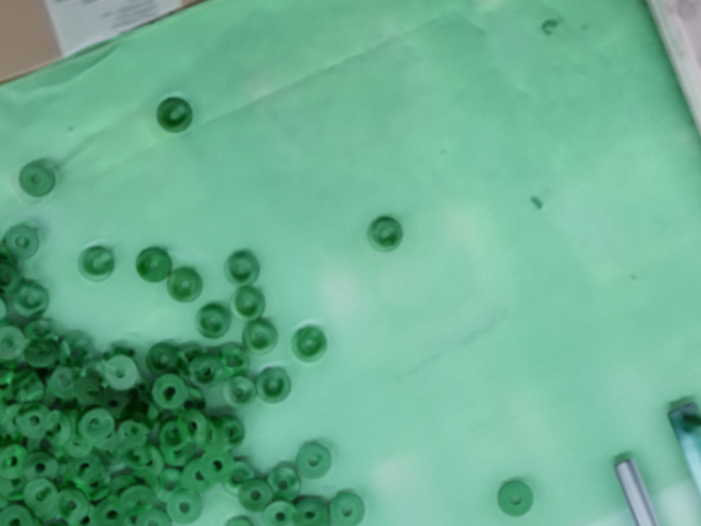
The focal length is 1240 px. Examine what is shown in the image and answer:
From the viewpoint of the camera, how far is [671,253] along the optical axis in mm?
355

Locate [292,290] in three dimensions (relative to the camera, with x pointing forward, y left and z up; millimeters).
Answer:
(357, 17, -8)

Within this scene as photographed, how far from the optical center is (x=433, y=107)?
0.361m

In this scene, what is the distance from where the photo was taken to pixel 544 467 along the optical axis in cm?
35.1

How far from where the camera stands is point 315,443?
0.351 m

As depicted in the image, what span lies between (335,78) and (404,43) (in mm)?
22

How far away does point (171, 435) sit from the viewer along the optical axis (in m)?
0.350

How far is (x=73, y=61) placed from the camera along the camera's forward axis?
363 millimetres

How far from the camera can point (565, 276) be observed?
0.355 meters

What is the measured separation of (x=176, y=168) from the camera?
36.2 cm

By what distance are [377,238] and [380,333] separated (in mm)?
27

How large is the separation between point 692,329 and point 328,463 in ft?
0.367

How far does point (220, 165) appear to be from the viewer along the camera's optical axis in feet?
1.185

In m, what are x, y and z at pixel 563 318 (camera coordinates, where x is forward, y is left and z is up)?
(0.354, -0.061, -0.016)

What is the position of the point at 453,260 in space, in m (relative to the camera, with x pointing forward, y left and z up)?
(0.357, -0.030, 0.001)
